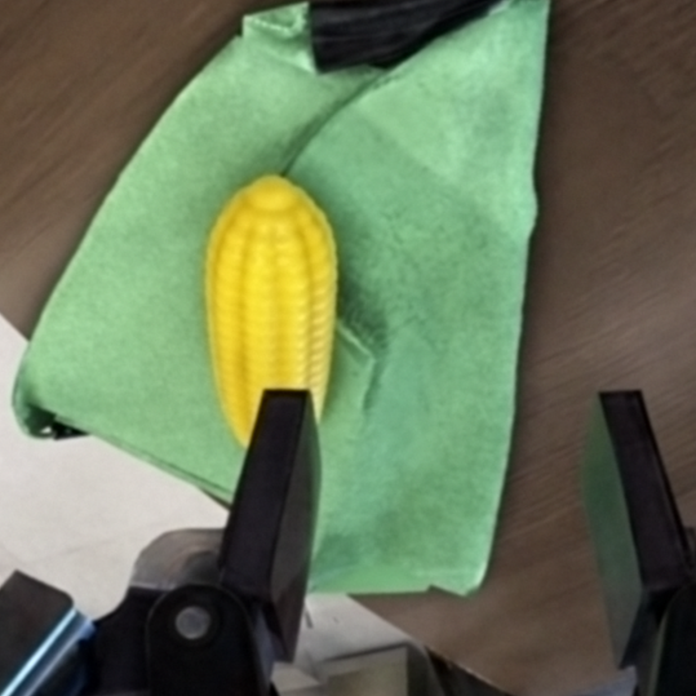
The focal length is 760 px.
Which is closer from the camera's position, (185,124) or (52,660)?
(52,660)

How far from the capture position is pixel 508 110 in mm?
179

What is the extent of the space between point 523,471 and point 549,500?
0.021 meters

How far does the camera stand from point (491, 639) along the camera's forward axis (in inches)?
14.32

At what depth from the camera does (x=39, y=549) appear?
5.582 ft

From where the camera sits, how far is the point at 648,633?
8.5 centimetres

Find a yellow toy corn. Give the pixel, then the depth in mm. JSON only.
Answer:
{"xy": [288, 266], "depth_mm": 178}

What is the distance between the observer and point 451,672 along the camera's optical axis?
38.0 cm

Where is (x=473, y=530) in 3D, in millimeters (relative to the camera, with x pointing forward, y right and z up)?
(287, 47, -72)

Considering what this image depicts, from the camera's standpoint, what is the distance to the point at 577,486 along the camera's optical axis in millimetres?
282

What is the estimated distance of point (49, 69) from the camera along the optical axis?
0.195 metres

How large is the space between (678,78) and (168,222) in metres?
0.151

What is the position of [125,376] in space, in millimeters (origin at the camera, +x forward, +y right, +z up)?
(261, -78, -12)

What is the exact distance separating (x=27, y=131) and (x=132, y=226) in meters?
0.044

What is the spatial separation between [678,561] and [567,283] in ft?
0.486

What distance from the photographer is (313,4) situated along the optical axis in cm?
17.0
